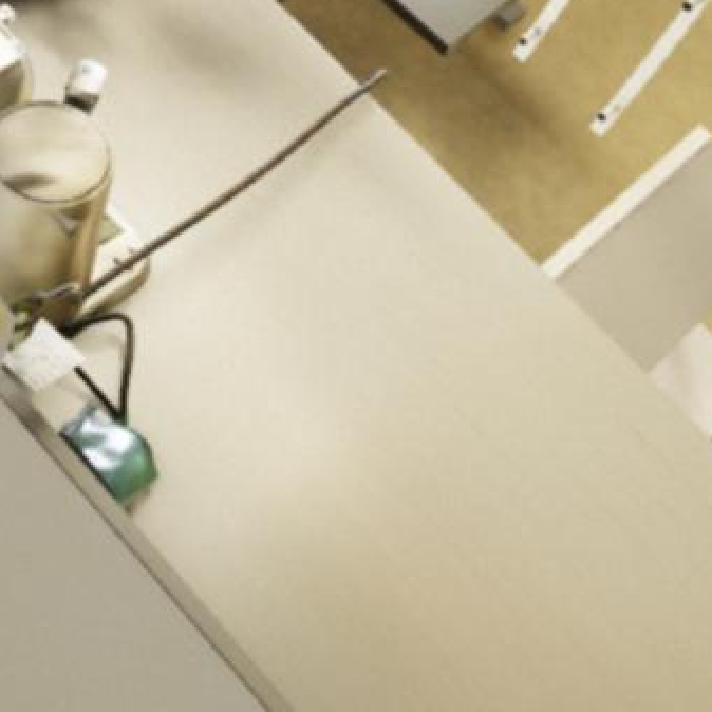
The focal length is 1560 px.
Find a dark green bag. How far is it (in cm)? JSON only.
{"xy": [96, 448], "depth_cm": 154.2}
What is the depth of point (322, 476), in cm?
164.3
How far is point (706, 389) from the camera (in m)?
3.019
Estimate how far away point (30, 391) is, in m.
1.600
